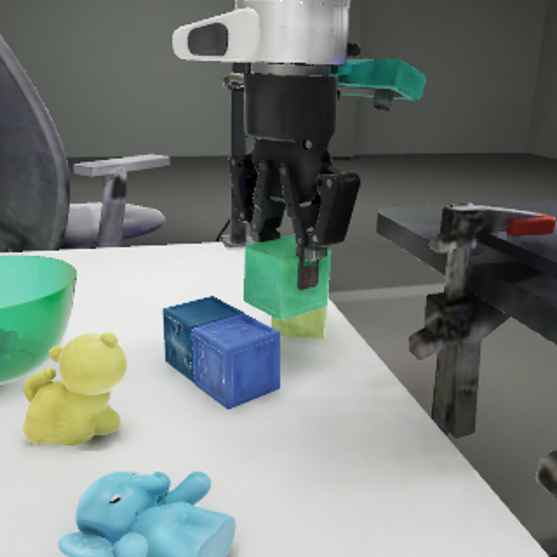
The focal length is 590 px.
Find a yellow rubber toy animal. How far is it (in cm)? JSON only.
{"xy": [70, 416], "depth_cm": 41.6}
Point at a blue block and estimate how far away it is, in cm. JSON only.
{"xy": [244, 375], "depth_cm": 47.3}
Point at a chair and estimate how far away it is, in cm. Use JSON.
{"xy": [30, 214], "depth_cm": 156.9}
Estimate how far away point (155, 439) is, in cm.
43.2
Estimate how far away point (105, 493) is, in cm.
32.4
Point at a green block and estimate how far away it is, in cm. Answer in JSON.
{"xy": [267, 284], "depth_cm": 49.7}
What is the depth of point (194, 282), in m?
0.75
